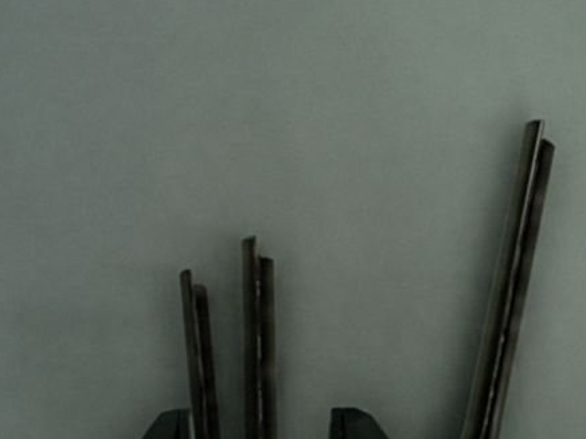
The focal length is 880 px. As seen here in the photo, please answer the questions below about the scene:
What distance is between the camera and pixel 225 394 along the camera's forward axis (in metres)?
0.116

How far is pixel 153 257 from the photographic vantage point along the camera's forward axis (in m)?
0.120

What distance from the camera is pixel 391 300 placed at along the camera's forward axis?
119 millimetres

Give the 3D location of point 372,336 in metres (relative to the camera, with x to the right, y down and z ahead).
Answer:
(0.010, 0.015, 0.118)

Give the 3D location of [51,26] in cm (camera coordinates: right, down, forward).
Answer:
(-3.6, -2.9, 12.9)

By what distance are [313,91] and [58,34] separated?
0.039 m

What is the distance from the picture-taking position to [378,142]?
0.124 meters

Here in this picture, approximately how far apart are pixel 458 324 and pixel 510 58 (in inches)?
1.55

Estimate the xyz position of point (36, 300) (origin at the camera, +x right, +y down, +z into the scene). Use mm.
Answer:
(-35, 11, 118)

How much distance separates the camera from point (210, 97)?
0.126 meters

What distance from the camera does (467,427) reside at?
0.368 ft

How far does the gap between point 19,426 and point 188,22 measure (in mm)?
62

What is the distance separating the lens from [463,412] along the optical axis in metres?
0.115

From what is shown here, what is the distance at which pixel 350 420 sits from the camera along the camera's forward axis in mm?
92

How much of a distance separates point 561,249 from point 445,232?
0.050 ft

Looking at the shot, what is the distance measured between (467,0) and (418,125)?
0.070 ft

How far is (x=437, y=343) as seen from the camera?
11.8 cm

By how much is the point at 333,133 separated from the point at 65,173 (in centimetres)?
3.9
